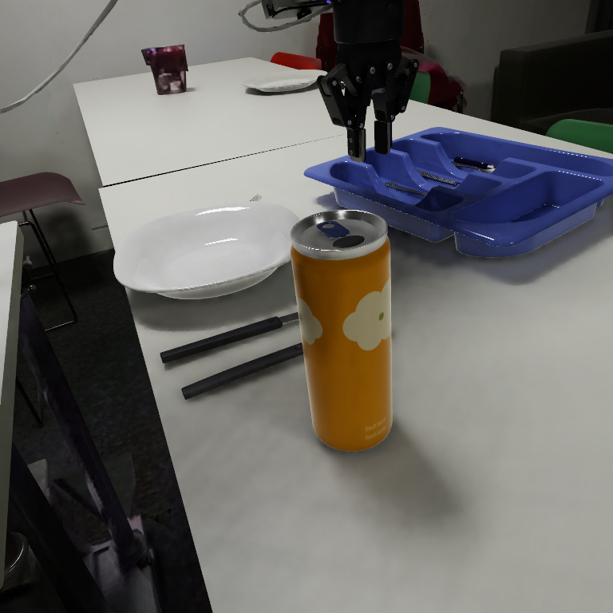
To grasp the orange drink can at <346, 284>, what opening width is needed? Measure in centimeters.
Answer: approx. 5 cm
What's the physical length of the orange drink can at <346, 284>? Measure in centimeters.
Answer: approx. 16 cm
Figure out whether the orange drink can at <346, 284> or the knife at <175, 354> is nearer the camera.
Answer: the orange drink can
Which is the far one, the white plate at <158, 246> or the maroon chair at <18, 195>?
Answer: the maroon chair
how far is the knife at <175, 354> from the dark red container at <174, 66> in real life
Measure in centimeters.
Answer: approx. 141 cm
